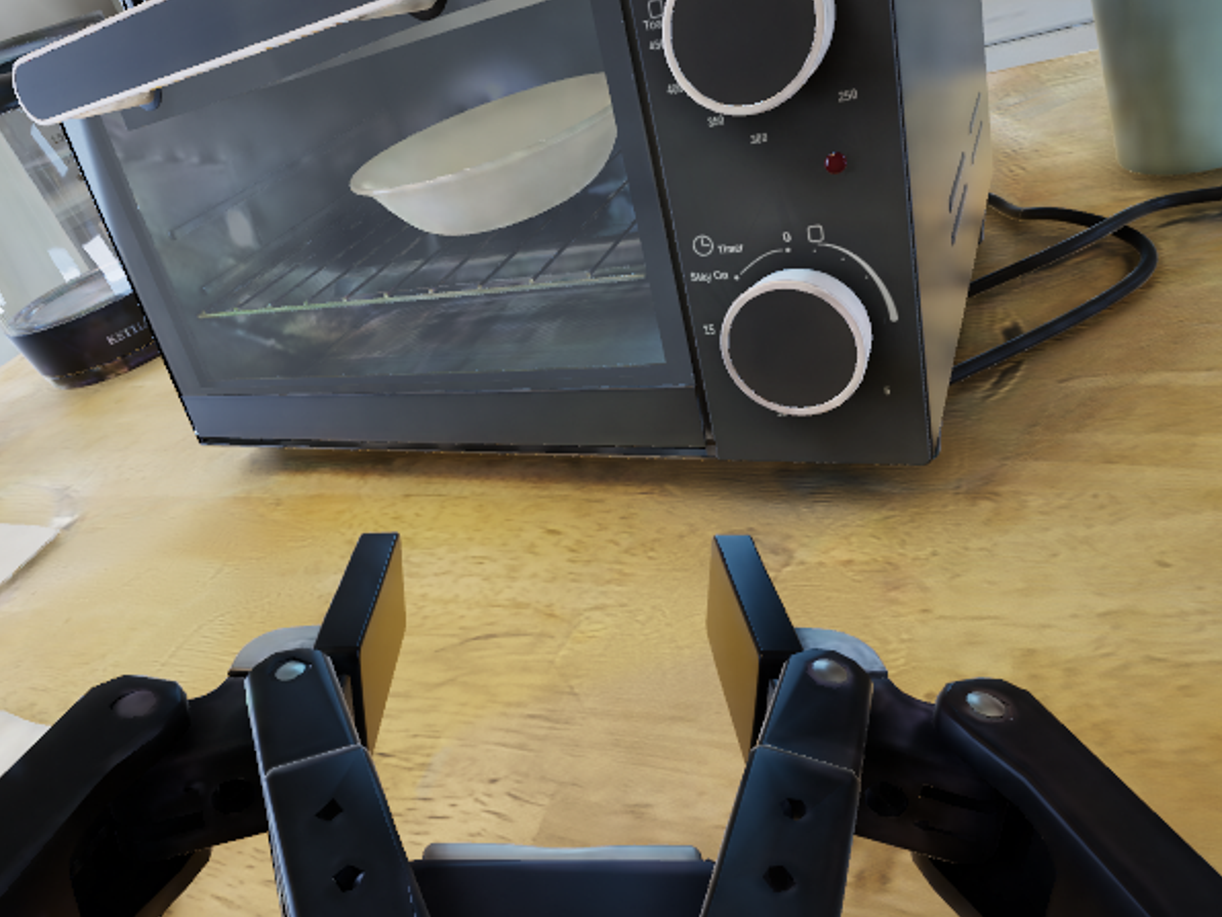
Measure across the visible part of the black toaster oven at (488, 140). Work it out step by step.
Real span: about 38.7 cm
Endpoints: (66, 140), (989, 140)
Span in pixels = 989 - 66 = 923 px
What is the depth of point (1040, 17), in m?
1.308
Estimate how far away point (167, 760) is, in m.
0.108
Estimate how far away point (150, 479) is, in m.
0.491
